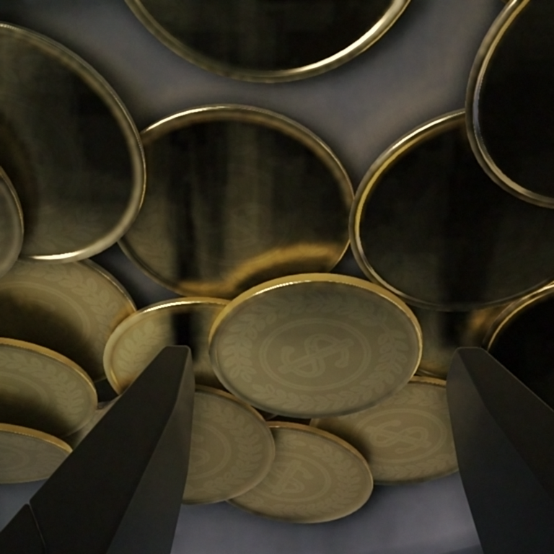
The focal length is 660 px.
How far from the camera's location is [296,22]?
71 mm

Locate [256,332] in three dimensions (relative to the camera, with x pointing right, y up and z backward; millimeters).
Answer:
(-3, -9, -100)

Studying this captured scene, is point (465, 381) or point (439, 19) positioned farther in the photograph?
point (465, 381)

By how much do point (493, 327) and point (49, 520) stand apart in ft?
0.221

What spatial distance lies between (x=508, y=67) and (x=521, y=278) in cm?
3.4

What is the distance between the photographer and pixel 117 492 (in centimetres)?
7.1

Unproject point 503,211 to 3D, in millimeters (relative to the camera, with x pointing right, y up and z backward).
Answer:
(30, 9, -86)

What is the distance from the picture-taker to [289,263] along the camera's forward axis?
9.5cm

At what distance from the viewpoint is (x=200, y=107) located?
78 millimetres

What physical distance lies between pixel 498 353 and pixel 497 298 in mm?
11

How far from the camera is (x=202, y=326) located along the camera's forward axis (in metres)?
0.102

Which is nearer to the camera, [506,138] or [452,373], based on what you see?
[506,138]

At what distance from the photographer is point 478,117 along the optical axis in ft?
0.243

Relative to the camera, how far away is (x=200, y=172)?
8.4cm

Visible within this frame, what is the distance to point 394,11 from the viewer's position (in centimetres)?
7.0
